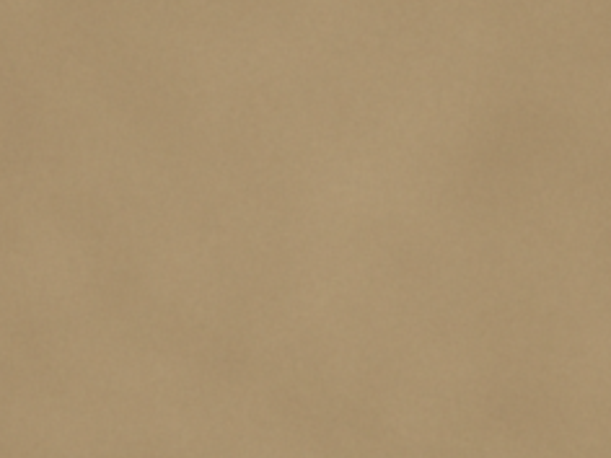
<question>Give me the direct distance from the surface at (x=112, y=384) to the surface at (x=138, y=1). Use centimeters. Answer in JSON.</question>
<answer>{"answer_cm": 6.2}</answer>
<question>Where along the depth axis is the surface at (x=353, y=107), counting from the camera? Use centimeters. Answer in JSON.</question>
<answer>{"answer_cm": 22.3}</answer>
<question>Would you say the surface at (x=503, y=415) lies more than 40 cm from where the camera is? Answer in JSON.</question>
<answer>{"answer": false}</answer>
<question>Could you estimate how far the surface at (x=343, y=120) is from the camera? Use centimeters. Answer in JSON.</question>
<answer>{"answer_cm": 22.4}</answer>
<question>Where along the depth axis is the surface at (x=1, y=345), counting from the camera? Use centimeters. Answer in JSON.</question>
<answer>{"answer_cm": 26.8}</answer>
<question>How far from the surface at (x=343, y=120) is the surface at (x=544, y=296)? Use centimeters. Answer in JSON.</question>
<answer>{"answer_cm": 3.4}</answer>
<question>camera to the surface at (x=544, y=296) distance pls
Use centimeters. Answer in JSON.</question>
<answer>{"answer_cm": 22.1}</answer>
